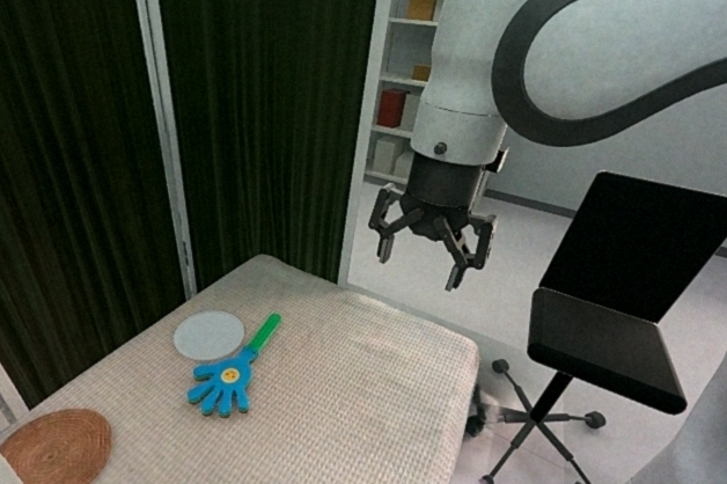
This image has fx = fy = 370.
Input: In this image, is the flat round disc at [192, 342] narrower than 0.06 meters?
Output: No
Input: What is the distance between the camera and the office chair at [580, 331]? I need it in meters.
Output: 1.250
